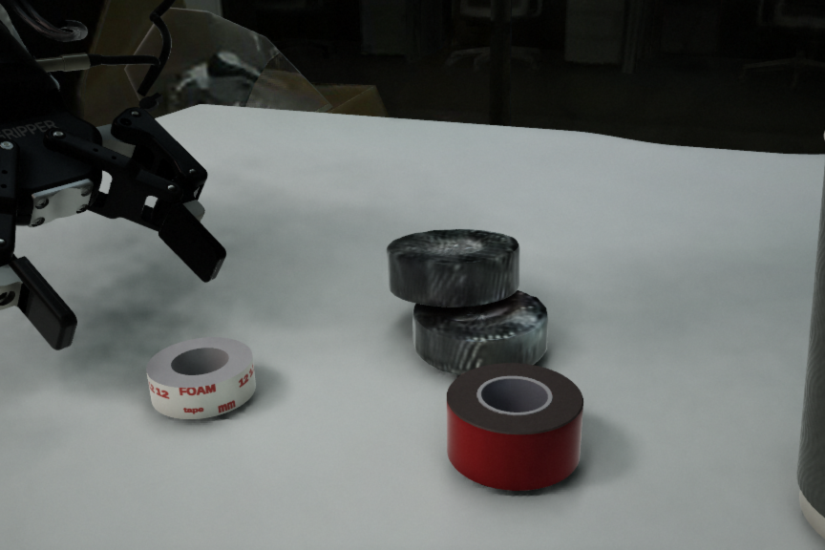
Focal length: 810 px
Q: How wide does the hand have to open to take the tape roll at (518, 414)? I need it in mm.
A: 51 millimetres
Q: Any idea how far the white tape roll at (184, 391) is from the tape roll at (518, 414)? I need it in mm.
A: 142 millimetres
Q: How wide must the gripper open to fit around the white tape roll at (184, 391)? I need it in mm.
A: 45 millimetres
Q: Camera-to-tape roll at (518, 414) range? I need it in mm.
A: 302 millimetres
